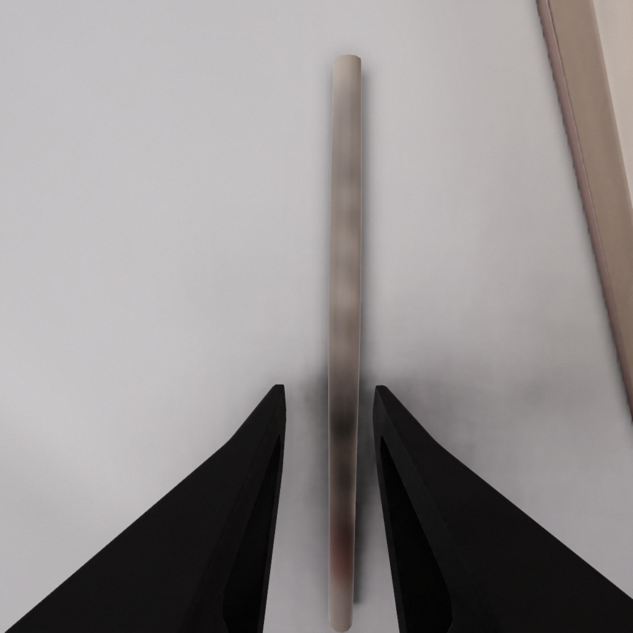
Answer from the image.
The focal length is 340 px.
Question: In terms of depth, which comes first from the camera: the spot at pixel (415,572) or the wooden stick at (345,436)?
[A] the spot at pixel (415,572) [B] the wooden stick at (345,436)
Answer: A

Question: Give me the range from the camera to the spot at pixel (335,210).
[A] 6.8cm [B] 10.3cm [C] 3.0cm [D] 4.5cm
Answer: B

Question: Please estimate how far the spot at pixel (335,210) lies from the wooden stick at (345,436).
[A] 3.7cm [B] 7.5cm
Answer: B

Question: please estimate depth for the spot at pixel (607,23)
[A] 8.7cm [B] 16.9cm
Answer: A

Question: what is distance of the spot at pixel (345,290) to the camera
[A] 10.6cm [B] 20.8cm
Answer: A

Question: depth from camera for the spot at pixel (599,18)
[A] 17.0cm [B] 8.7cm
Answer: B

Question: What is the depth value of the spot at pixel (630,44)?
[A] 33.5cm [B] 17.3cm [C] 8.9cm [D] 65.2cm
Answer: C

